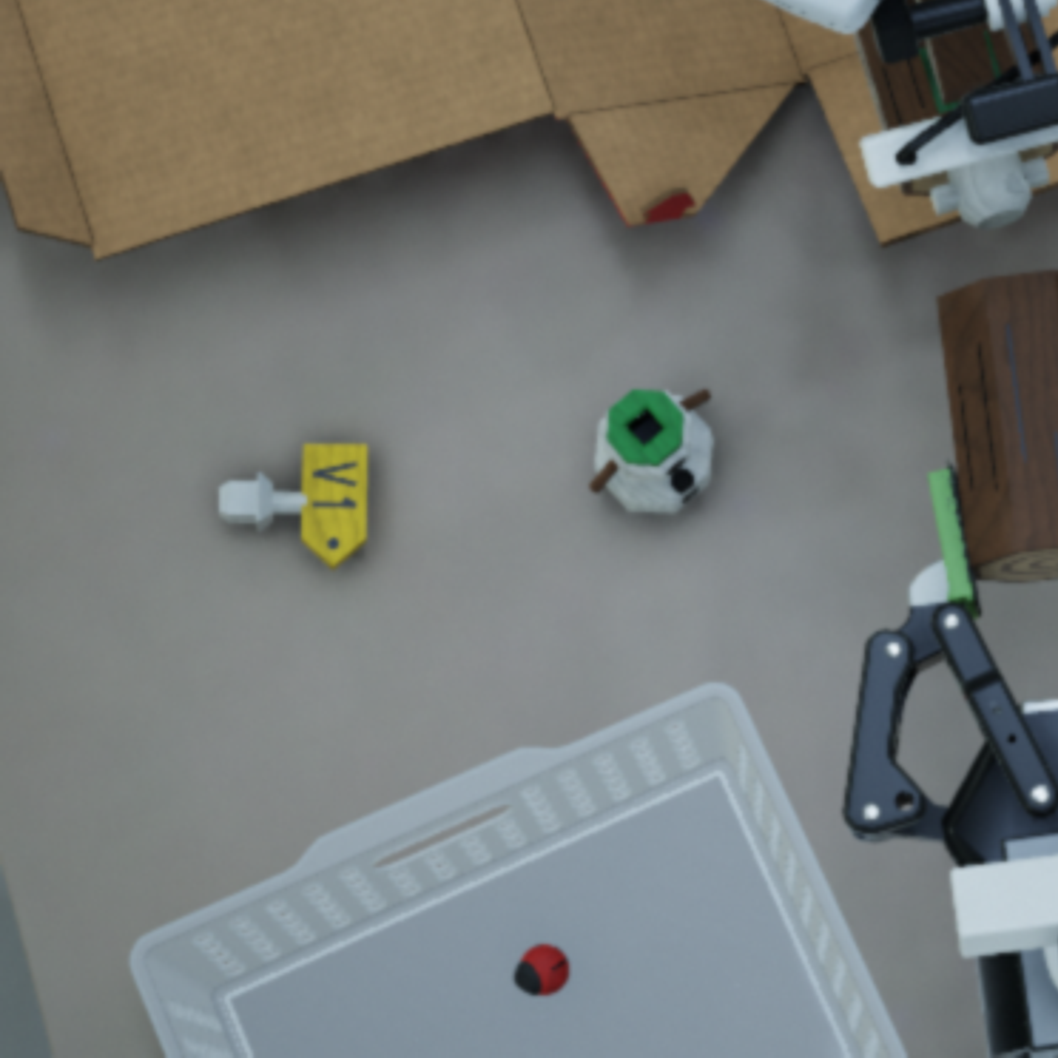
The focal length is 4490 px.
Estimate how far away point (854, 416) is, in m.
1.547
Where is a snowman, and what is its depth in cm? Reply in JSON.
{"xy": [649, 453], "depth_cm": 149.4}
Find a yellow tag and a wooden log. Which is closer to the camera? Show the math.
Yellow tag: at (325, 467), depth ≈ 153.8 cm
Wooden log: at (1050, 524), depth ≈ 129.4 cm
Comparison: 129.4 < 153.8
Answer: wooden log
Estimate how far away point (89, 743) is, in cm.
152.5
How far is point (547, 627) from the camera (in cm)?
153.1
